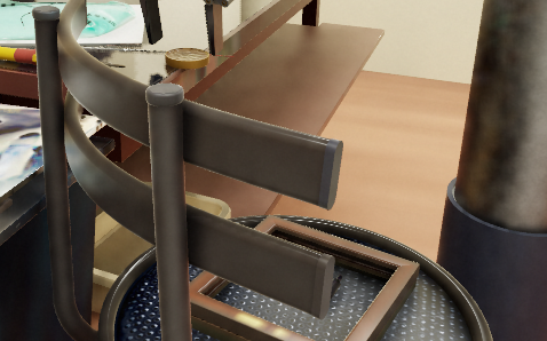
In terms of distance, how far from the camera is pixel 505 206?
0.894 meters

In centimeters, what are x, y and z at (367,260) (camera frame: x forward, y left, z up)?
(76.0, -9.7, -9.2)

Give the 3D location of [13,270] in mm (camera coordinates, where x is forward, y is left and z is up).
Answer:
(648, 233, -89)

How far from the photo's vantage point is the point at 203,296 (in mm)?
684

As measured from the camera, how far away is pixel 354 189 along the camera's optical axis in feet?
8.734

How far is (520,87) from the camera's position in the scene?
0.829 m

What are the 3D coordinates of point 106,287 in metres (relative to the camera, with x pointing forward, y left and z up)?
(0.977, 0.224, -0.156)

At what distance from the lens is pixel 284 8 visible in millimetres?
1194

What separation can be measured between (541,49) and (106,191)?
21.06 inches

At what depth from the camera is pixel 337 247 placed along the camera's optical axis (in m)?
0.774

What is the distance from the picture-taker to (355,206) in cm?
254.8

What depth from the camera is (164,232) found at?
43.0cm

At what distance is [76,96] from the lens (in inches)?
19.35
